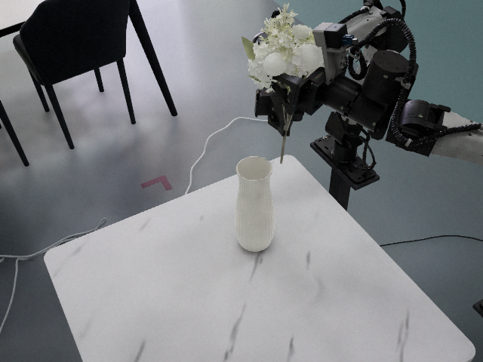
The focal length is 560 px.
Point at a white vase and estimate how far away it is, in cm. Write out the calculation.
Position in the image: (250, 237)
Opposite edges: (235, 204), (273, 204)
Span in the image = 273 − 235 = 38 px
True span ≈ 8.6 cm
Distance from the camera = focal length × true span / span in the image = 560 × 8.6 / 38 = 126.7 cm
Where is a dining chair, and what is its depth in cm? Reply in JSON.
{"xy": [41, 38], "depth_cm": 219.1}
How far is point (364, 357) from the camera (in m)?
1.131
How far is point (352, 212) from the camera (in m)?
2.399
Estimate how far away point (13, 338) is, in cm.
202.3
